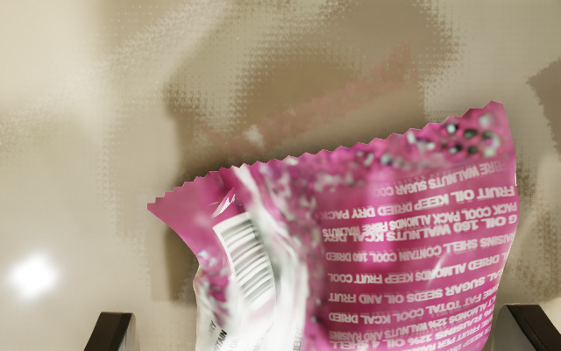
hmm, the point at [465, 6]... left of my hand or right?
right
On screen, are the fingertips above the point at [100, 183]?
no
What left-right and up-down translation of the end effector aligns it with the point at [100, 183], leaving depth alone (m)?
left 0.048, then up 0.031
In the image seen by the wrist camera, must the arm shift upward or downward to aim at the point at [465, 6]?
up
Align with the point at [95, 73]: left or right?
left
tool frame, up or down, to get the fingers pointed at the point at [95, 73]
up
